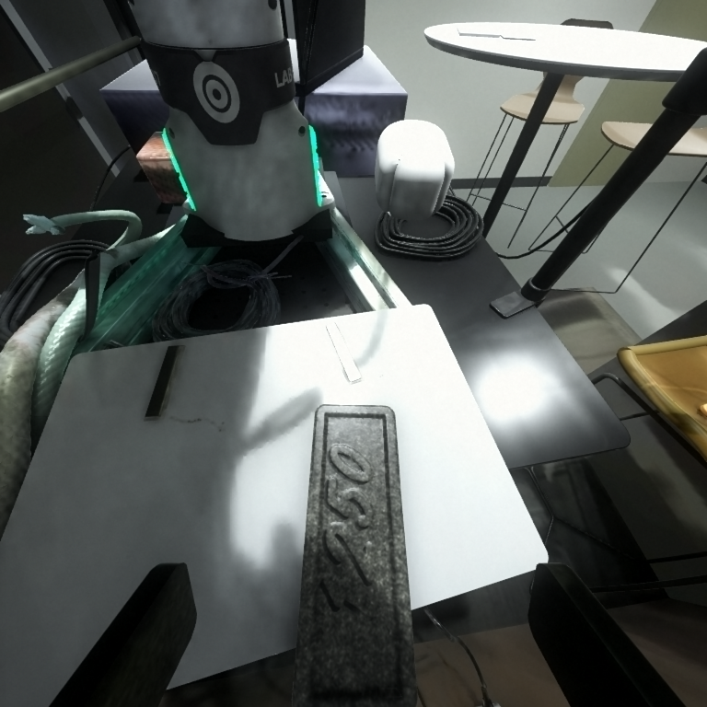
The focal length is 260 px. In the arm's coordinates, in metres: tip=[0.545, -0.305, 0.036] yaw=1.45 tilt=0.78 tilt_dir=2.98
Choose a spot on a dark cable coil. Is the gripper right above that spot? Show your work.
Dark cable coil: pixel (184, 299)
Where the gripper would land: (353, 532)
Error right in the picture ~ -0.186 m
Error up in the picture ~ 0.212 m
Picture right, in the arm's axes = (cos(yaw), sin(yaw)) = (cos(1.45), sin(1.45)) = (0.121, 0.993)
Picture up, in the arm's axes = (-sin(yaw), cos(yaw)) = (-0.993, 0.121)
Move = error right * picture right + error up * picture up = -0.186 * (0.121, 0.993) + 0.212 * (-0.993, 0.121) = (-0.233, -0.159) m
New position = tip + move = (0.545, -0.305) + (-0.233, -0.159) = (0.312, -0.464) m
Distance to move = sqrt((-0.233)**2 + (-0.159)**2) = 0.282 m
Lined up (within 0.02 m)? 0.282 >= 0.02, so no
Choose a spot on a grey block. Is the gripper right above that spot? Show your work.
Grey block: pixel (343, 608)
Where the gripper would land: (353, 532)
Error right in the picture ~ -0.005 m
Error up in the picture ~ -0.028 m
Picture right, in the arm's axes = (cos(yaw), sin(yaw)) = (cos(1.45), sin(1.45)) = (0.121, 0.993)
Picture up, in the arm's axes = (-sin(yaw), cos(yaw)) = (-0.993, 0.121)
Move = error right * picture right + error up * picture up = -0.005 * (0.121, 0.993) + (-0.028) * (-0.993, 0.121) = (0.027, -0.008) m
New position = tip + move = (0.545, -0.305) + (0.027, -0.008) = (0.572, -0.313) m
Distance to move = sqrt(0.027**2 + (-0.008)**2) = 0.028 m
Lined up (within 0.02 m)? 0.028 >= 0.02, so no
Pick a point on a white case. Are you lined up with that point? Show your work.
White case: pixel (418, 186)
Where the gripper would land: (353, 532)
Error right in the picture ~ 0.089 m
Error up in the picture ~ 0.384 m
Picture right, in the arm's axes = (cos(yaw), sin(yaw)) = (cos(1.45), sin(1.45)) = (0.121, 0.993)
Picture up, in the arm's axes = (-sin(yaw), cos(yaw)) = (-0.993, 0.121)
Move = error right * picture right + error up * picture up = 0.089 * (0.121, 0.993) + 0.384 * (-0.993, 0.121) = (-0.371, 0.135) m
New position = tip + move = (0.545, -0.305) + (-0.371, 0.135) = (0.174, -0.170) m
Distance to move = sqrt((-0.371)**2 + 0.135**2) = 0.395 m
Lined up (within 0.02 m)? 0.395 >= 0.02, so no
